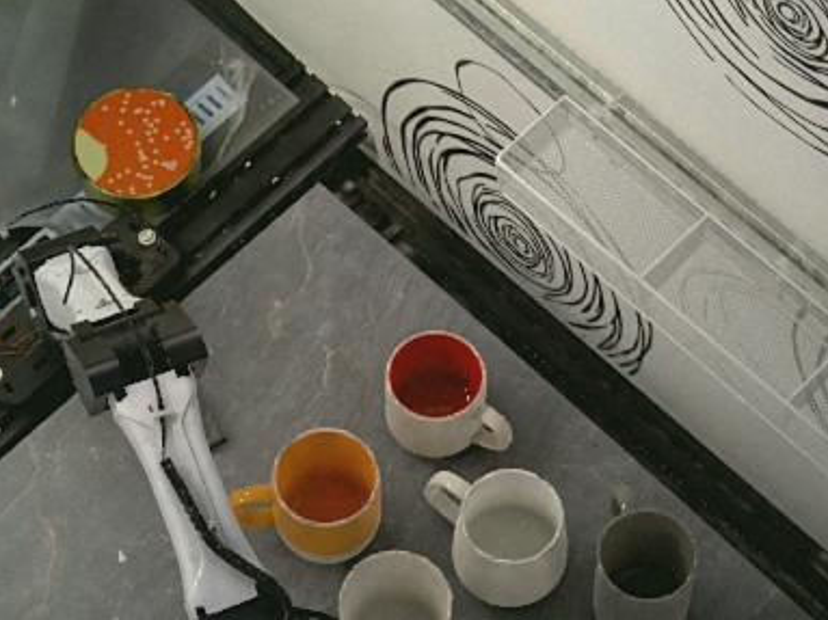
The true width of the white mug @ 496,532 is 0.09 metres.
